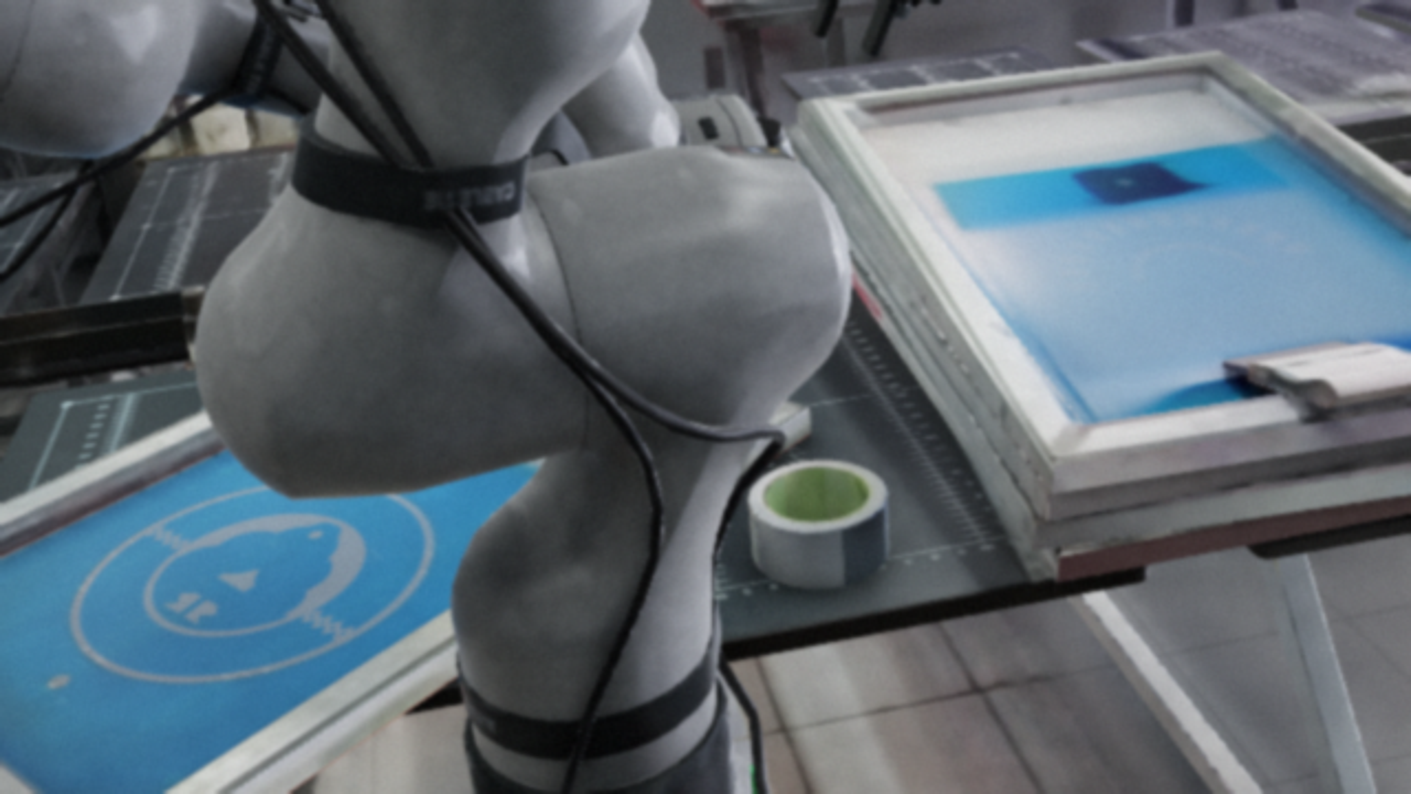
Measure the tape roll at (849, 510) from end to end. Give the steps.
True size ~ 9.9 cm
Opposite edges: (749, 524), (888, 524)
Apparent size = 888 - 749 = 139 px
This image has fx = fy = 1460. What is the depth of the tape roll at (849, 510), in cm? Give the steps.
Distance from the camera = focal length * true size / apparent size = 1460 * 9.9 / 139 = 104.0 cm
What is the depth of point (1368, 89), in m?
1.989
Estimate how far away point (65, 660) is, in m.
1.027
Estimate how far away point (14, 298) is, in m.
1.688
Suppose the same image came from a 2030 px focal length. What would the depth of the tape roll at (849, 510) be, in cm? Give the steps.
Distance from the camera = focal length * true size / apparent size = 2030 * 9.9 / 139 = 144.6 cm
